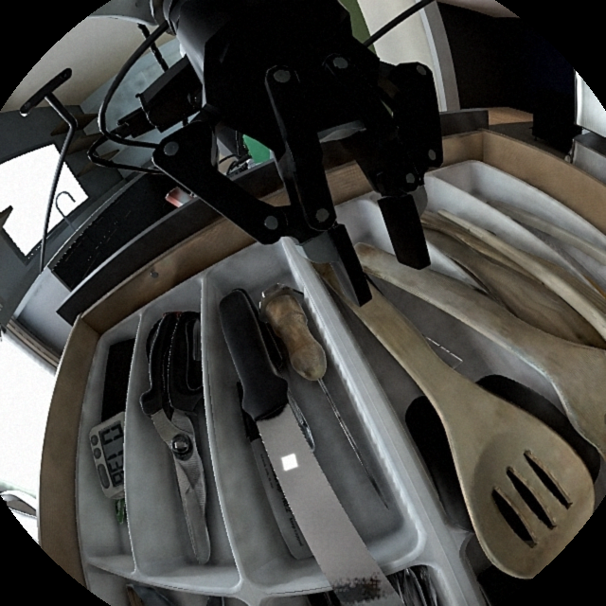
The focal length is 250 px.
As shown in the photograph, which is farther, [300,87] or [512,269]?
[512,269]

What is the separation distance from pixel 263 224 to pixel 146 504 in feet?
0.689

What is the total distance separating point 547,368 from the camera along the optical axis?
0.261 feet

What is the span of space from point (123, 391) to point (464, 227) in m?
0.386

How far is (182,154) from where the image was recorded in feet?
0.224

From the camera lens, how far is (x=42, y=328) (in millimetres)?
962

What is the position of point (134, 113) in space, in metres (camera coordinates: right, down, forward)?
(-0.122, -0.137, 0.111)

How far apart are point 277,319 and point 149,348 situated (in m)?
0.146

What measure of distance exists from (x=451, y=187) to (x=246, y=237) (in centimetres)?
22.8

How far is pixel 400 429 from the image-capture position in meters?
0.101

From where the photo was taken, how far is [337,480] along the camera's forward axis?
12.8 centimetres

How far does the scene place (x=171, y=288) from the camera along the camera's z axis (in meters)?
0.255

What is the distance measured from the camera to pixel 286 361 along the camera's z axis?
0.201 m

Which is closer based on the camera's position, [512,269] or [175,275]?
[512,269]

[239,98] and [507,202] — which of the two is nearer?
[239,98]

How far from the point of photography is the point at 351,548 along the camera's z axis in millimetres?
69

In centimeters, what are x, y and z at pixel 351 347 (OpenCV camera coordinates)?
(2.8, 2.6, 13.8)
